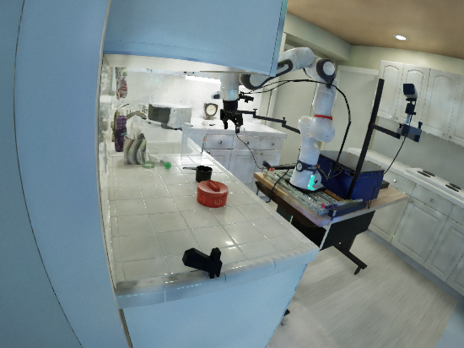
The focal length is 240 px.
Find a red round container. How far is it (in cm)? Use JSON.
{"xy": [210, 193], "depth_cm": 87.6}
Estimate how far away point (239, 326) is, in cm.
74.6
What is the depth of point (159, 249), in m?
0.63
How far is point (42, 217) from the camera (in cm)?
28.5
